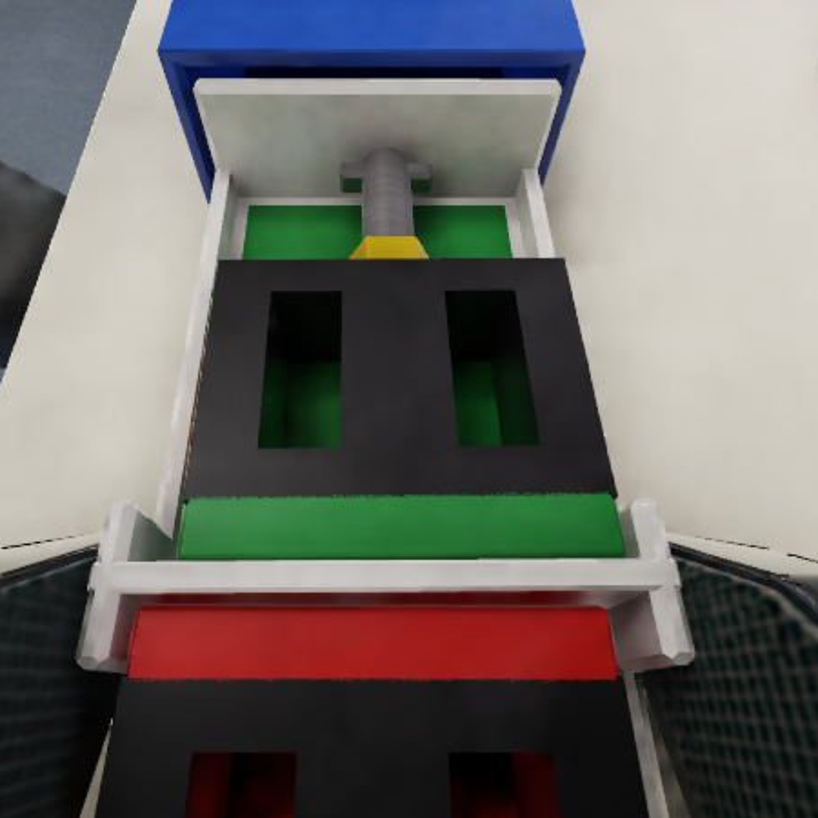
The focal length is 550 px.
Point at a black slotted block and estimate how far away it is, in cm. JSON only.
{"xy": [437, 668], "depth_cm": 5.1}
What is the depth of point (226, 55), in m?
0.08
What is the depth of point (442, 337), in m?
0.07
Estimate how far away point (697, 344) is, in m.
0.10
